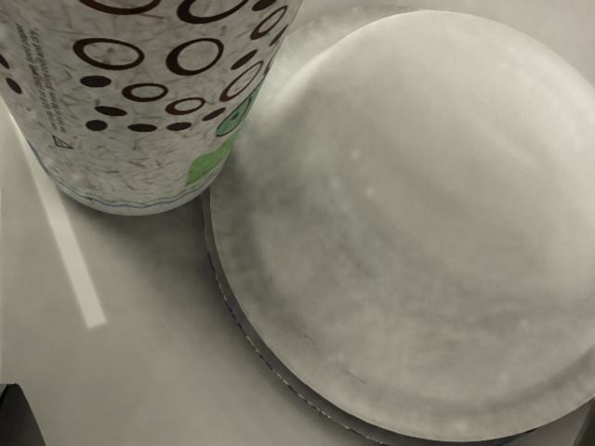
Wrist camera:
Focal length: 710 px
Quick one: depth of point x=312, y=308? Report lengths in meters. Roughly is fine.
0.19 m.
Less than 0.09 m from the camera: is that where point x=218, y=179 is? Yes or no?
No.
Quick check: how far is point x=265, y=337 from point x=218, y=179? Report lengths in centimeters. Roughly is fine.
5 cm.
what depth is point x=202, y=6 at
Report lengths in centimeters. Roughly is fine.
11 cm.
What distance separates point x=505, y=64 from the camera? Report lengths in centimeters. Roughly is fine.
21 cm.
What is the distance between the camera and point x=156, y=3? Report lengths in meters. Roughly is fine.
0.11 m.
